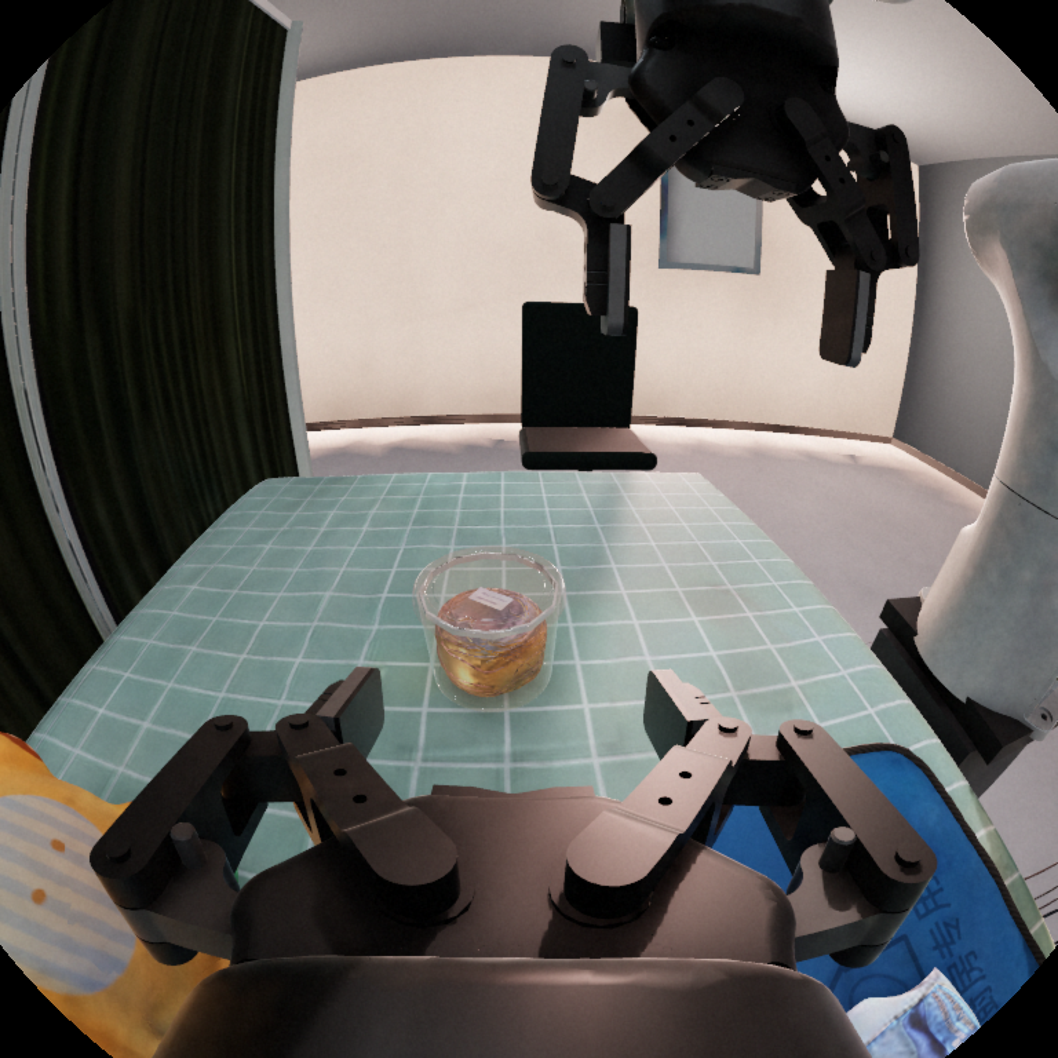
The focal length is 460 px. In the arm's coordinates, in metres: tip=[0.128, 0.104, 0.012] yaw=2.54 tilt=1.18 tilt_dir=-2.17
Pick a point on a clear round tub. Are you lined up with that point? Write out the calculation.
Clear round tub: at (459, 667)
Spot straight below the gripper: (516, 820)
Gap right in the image ~ -0.029 m
Gap up in the image ~ 0.071 m
Image right, in the arm's axes = (cos(yaw), sin(yaw)) = (cos(2.54), sin(2.54)) = (-0.824, 0.566)
Image up, in the arm's axes = (-sin(yaw), cos(yaw)) = (-0.566, -0.824)
Move = gap right * image right + gap up * image up = -0.029 * (-0.824, 0.566) + 0.071 * (-0.566, -0.824) = (-0.016, -0.075) m
Target = tip + move = (0.128, 0.104) + (-0.016, -0.075) = (0.112, 0.029) m
Distance to move = sqrt((-0.016)**2 + (-0.075)**2) = 0.077 m
Lined up (within 0.02 m)? 0.077 >= 0.02, so no
